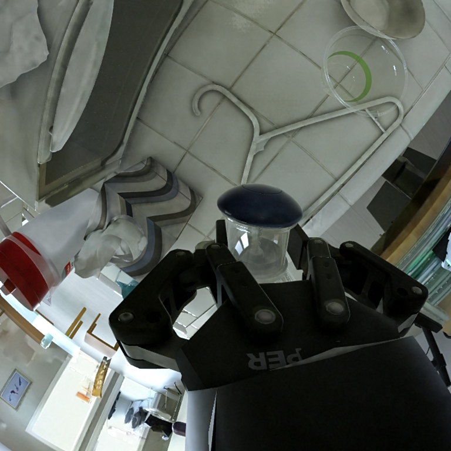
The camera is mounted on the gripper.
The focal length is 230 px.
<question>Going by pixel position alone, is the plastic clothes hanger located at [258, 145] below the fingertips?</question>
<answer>No.</answer>
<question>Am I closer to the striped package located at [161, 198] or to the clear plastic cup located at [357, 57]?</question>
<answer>The striped package is nearer.</answer>
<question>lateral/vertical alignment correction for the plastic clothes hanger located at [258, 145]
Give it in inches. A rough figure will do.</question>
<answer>You'd go 1 inch right and 2 inches up.</answer>
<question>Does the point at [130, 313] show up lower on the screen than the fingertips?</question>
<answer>Yes.</answer>
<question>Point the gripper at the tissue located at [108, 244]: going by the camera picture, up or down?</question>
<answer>Go down to aim at the tissue located at [108, 244].</answer>
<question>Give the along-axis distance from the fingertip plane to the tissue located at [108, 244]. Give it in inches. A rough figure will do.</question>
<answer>The tissue located at [108, 244]: 3 inches.</answer>
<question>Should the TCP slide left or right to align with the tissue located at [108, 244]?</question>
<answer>That's left.</answer>
